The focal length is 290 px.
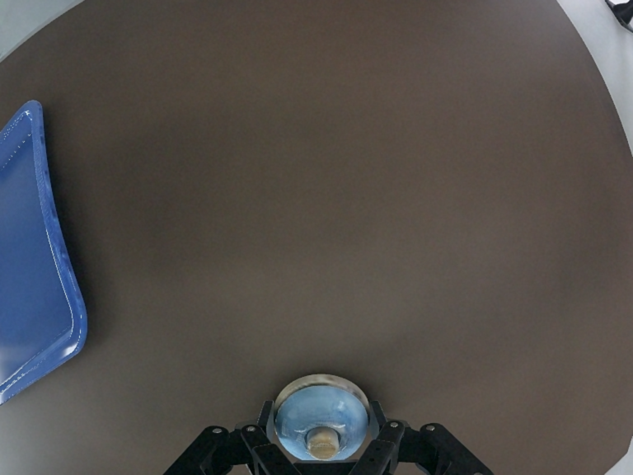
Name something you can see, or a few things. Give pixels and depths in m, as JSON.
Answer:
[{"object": "light blue domed disc", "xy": [344, 418], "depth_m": 0.148}]

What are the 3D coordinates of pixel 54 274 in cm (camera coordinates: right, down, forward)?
(-23.1, 3.2, 18.3)

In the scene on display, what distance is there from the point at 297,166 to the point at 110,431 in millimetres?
281

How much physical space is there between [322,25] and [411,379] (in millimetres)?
288

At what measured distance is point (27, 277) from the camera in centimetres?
18.3

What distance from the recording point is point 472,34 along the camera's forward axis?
20.4 centimetres

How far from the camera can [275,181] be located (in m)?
0.192

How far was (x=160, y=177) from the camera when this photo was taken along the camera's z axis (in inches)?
7.57

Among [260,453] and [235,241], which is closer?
[260,453]

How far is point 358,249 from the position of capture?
188mm

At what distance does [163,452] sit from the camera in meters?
0.175

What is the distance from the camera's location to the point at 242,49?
201 millimetres

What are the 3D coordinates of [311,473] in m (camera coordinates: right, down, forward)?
(-0.002, 0.102, 0.097)

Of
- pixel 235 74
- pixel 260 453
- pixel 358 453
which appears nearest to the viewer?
pixel 260 453

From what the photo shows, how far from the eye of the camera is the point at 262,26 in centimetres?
20.3

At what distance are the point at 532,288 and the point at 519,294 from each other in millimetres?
14

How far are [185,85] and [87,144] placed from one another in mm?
105
